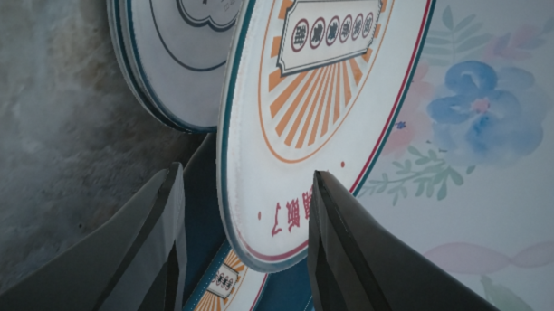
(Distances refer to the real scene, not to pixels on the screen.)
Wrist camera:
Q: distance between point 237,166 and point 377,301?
approximately 10.0cm
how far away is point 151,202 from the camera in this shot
approximately 9.3cm
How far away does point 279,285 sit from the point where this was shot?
approximately 50.3cm
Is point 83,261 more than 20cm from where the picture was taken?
no
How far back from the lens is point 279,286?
approximately 50.2cm
